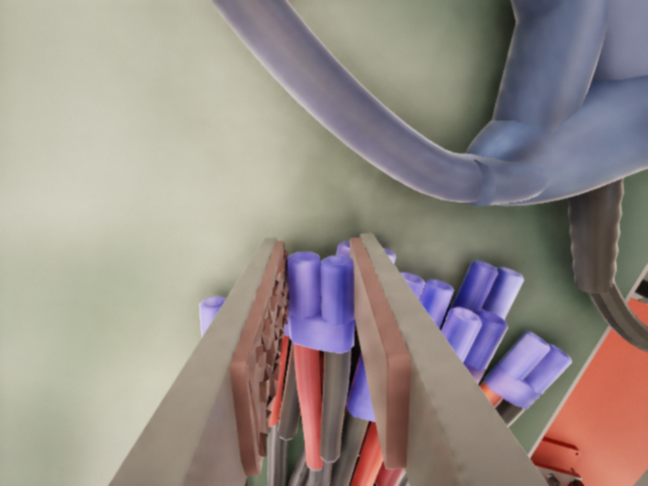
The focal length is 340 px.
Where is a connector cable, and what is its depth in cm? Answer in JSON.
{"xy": [329, 334], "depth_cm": 9.0}
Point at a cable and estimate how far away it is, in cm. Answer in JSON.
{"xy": [279, 450], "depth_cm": 12.4}
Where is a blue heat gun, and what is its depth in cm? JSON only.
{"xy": [553, 74], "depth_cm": 6.4}
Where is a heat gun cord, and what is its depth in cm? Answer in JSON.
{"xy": [625, 325], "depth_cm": 9.9}
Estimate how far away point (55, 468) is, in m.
0.131
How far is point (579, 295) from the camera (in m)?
0.113
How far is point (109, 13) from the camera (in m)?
0.086
